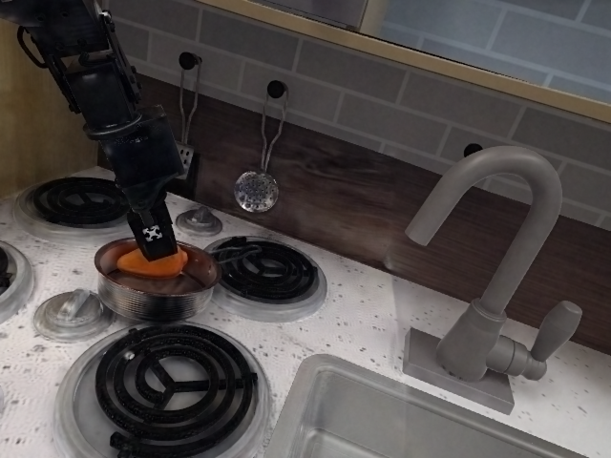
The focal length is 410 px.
How much distance separates the camera from the silver slotted ladle at (271, 186) in inches? Round it.
By my estimate, the silver slotted ladle at (271, 186) is 19 inches from the camera.

I'd like the distance from the camera to the tap lever at (552, 340). (Unit: inches) Round it.
The estimated depth of the tap lever at (552, 340) from the camera is 13 inches.

Say how far the slotted spatula at (191, 148) is from the tap lever at (552, 340). (Unit: inches) Round it.
The straight-line distance between the slotted spatula at (191, 148) and the tap lever at (552, 340) is 16 inches.

Between the silver slotted ladle at (271, 186) and the stove knob at (85, 306), how far is it in inches? Round it.
The silver slotted ladle at (271, 186) lies at a distance from the stove knob at (85, 306) of about 9 inches.

Longest side of the tap lever at (552, 340) — how long in inches? Round it.
In real life, the tap lever at (552, 340) is about 2 inches long.

Compute the depth of the tap spout at (443, 197) in camera coordinates. (Unit: inches) Round it.
From where the picture was taken, the tap spout at (443, 197) is about 11 inches away.

